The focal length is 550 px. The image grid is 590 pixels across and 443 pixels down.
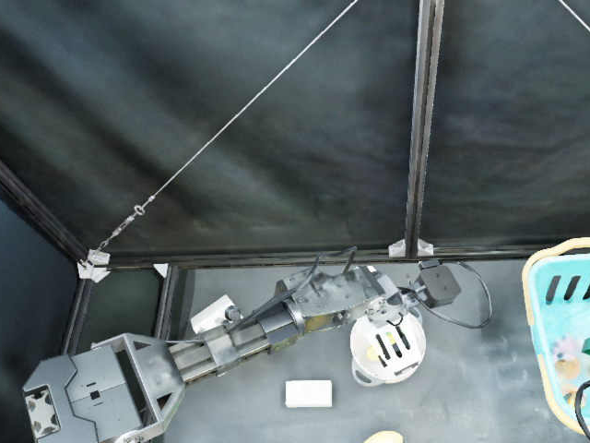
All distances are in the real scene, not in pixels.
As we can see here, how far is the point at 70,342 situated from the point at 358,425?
0.511m

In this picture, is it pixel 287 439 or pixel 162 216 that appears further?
pixel 162 216

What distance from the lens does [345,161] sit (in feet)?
2.505

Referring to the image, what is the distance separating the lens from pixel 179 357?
1.814 feet

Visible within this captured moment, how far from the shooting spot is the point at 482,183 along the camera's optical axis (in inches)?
31.35

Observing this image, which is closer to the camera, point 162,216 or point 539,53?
point 539,53

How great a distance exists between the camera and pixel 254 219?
91.0 centimetres

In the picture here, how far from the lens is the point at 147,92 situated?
66.3cm

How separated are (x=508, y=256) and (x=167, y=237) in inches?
23.32

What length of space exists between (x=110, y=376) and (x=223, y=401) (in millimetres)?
406

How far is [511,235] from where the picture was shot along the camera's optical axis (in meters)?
0.926

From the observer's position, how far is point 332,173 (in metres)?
0.789

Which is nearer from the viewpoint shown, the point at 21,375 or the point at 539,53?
the point at 539,53

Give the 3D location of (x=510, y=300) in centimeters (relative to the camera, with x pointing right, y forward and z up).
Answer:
(36.1, 91.4, -13.2)

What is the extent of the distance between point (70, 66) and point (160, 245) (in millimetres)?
429

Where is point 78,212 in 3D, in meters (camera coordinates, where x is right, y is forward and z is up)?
(-0.353, 0.914, 0.014)

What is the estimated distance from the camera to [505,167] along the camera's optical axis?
0.761m
